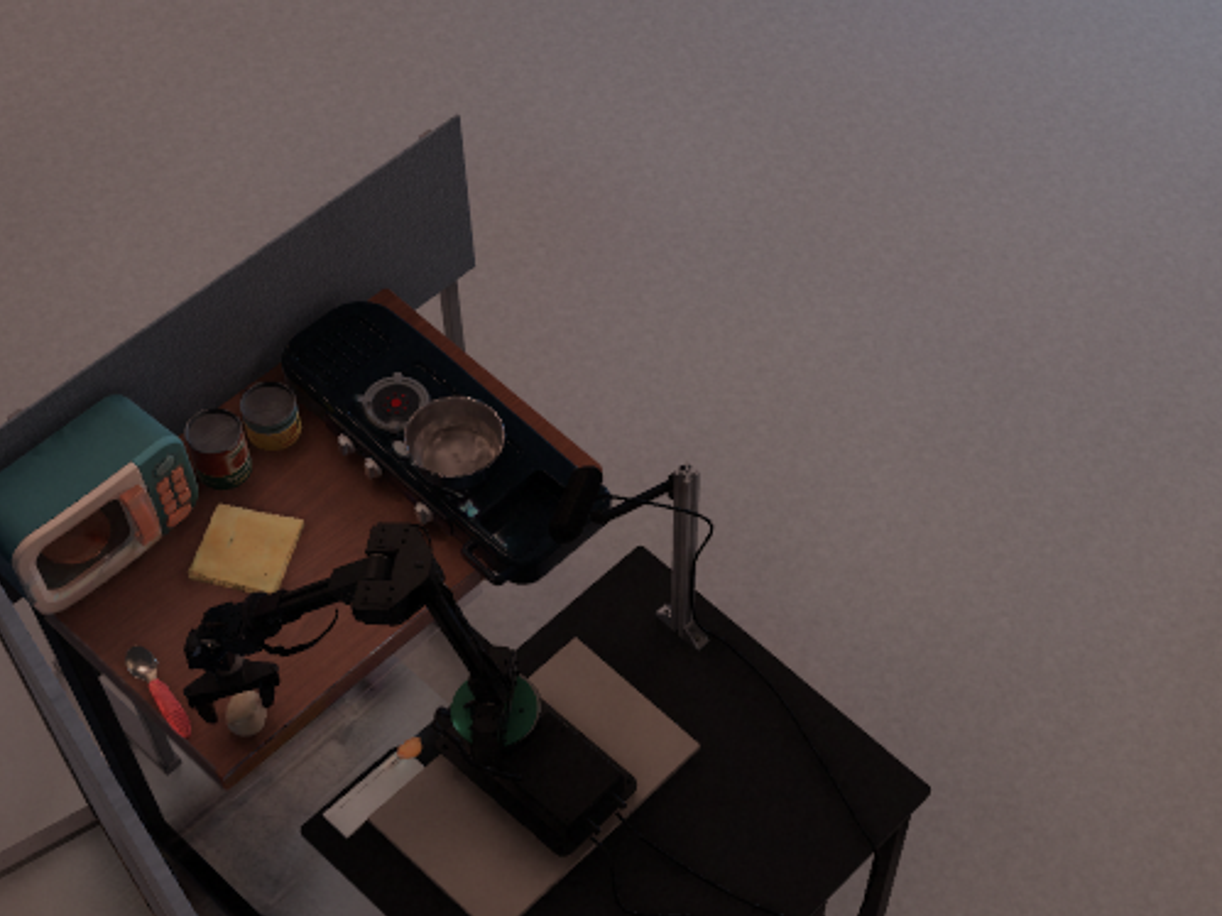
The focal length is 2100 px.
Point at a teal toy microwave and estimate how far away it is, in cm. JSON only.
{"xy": [113, 500], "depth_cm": 239.0}
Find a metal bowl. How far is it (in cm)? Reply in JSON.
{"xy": [468, 444], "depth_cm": 255.5}
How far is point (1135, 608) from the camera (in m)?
3.436
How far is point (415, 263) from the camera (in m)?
2.764
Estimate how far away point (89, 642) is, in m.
2.416
